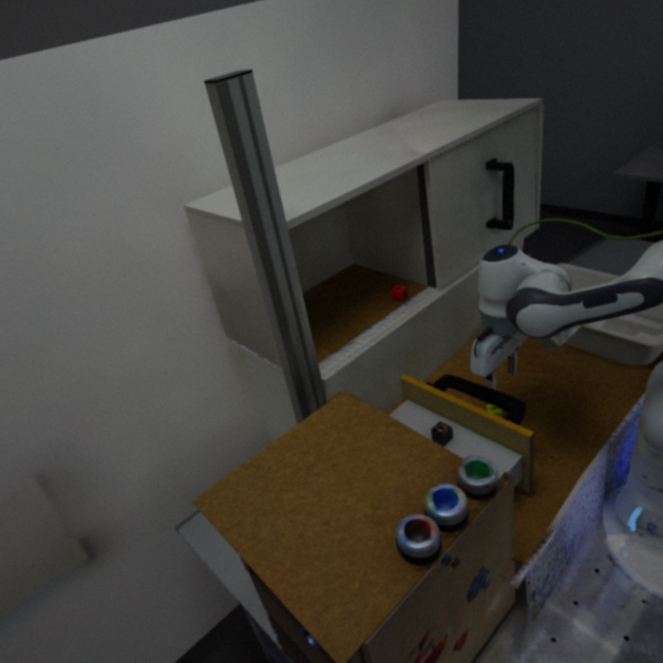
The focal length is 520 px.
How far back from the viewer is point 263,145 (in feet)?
2.901

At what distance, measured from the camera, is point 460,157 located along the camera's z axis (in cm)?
135.7

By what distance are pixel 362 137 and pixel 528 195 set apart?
551 mm

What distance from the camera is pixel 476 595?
3.245ft

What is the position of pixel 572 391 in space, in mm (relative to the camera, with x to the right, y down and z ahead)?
(631, 154, 1409)

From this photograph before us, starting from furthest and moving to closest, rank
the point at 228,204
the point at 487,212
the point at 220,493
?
the point at 487,212
the point at 228,204
the point at 220,493

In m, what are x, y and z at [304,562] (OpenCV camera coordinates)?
(-0.045, 0.376, 0.867)

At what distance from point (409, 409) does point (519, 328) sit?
37.6 cm

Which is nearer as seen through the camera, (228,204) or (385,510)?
(385,510)

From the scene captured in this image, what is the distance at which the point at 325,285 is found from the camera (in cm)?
160.7

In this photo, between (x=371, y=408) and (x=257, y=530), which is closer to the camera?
(x=257, y=530)

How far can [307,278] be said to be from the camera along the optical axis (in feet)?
5.207

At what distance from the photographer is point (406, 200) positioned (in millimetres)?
1402

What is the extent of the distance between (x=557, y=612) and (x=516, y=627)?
0.095m

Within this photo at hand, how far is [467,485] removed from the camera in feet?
2.960

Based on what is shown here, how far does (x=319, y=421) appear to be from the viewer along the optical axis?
1.132 m

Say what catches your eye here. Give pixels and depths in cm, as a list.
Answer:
- sliding cabinet door (476, 176): 142.6 cm
- green button (480, 490): 89.6 cm
- red button (428, 553): 81.8 cm
- blue button (456, 523): 86.0 cm

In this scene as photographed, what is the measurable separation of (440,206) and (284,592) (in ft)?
3.191
